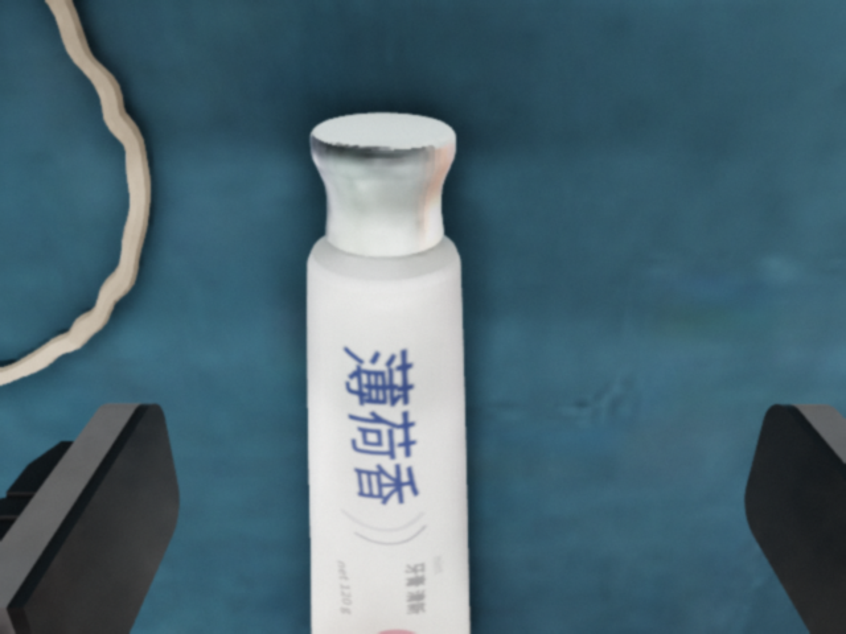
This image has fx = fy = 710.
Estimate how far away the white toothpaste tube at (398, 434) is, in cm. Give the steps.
True size ≈ 3.9 cm
Opposite edges: (308, 436), (465, 433)
Apparent size = √((465 - 308)² + (436 - 433)²) = 157 px
Distance = focal length × true size / apparent size = 710 × 3.9 / 157 = 17.6 cm
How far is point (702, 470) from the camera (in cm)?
20.5
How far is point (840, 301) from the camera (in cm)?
18.1
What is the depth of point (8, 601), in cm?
6.6
